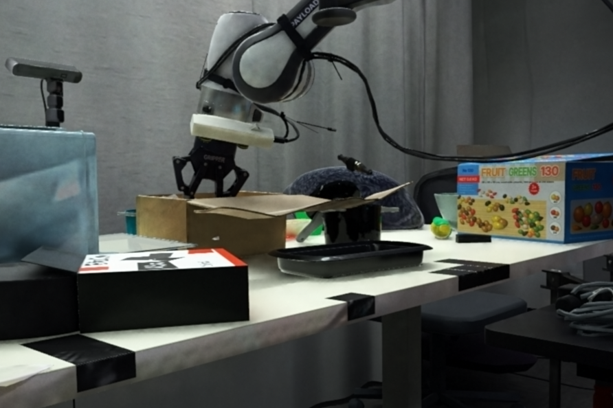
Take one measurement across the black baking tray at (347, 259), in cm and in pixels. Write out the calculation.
Real span ≈ 22.4 cm
Edges: (278, 266), (423, 251)
Span in pixels = √((423 - 278)² + (266 - 251)²) = 146 px
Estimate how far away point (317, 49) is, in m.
2.375
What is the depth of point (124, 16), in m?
1.789
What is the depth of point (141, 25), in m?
1.824
